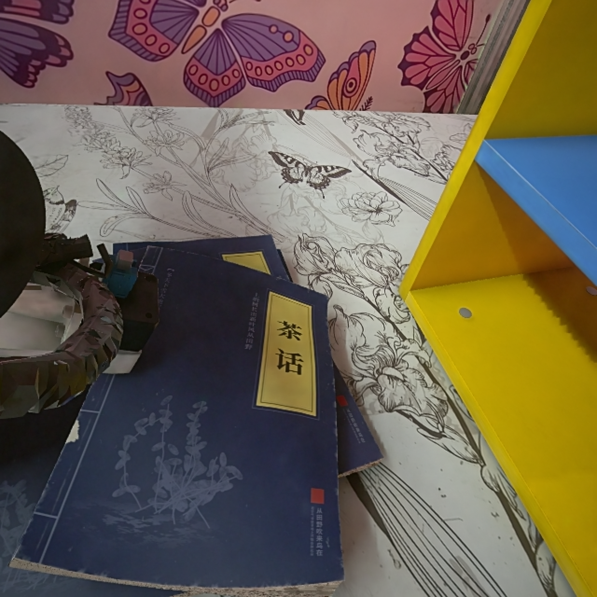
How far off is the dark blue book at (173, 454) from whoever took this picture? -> I'd estimate 8.0 inches.
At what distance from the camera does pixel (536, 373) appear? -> The camera is 12.0 inches from pixel (536, 373).
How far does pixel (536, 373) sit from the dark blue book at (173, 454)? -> I get 9.8 inches.
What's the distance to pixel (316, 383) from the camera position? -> It's about 9.6 inches away.
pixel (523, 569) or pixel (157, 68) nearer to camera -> Pixel (523, 569) is the nearer one.
